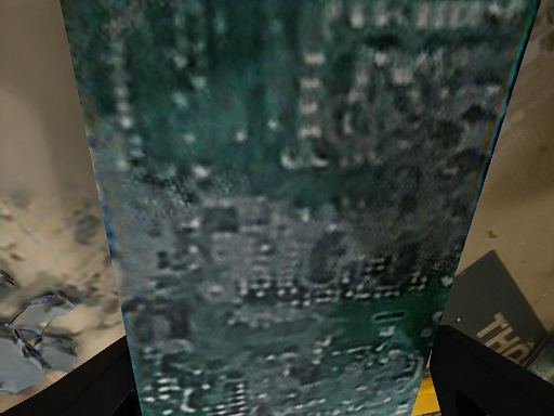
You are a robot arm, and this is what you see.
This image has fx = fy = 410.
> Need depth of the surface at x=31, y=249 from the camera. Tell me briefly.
It's about 12.8 cm away.
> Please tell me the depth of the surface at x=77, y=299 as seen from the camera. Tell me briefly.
14.1 cm, roughly.
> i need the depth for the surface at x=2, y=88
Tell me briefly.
Approximately 10.3 cm.
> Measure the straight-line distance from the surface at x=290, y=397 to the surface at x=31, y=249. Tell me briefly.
Close to 9.1 cm.
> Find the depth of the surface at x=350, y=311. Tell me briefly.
It's 9.0 cm away.
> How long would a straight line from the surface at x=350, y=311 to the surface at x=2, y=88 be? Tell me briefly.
Straight line: 10.1 cm.
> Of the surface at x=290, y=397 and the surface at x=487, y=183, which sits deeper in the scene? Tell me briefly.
It's the surface at x=487, y=183.
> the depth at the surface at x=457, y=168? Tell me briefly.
Roughly 7.7 cm from the viewpoint.
